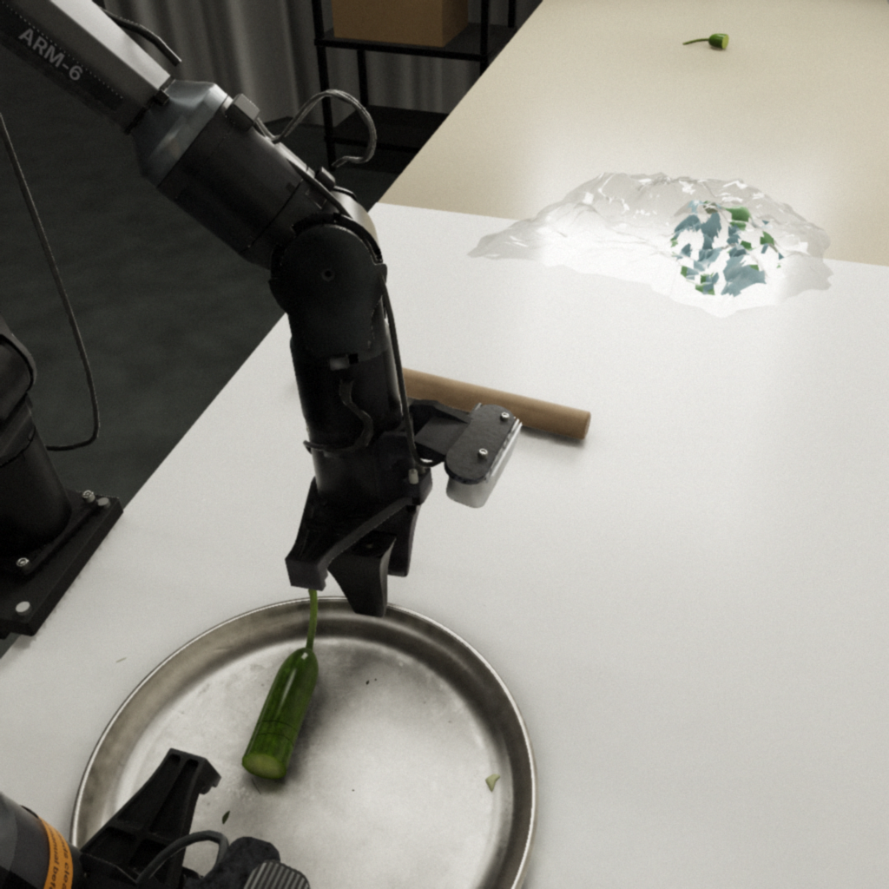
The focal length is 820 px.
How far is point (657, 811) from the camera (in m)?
0.474
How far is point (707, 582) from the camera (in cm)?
60.0
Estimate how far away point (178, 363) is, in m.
2.105
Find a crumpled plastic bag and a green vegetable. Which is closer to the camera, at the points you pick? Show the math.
Crumpled plastic bag: at (634, 222), depth: about 100.6 cm
Green vegetable: at (287, 709), depth: about 49.7 cm
Depths: 49.7 < 100.6
Closer: green vegetable
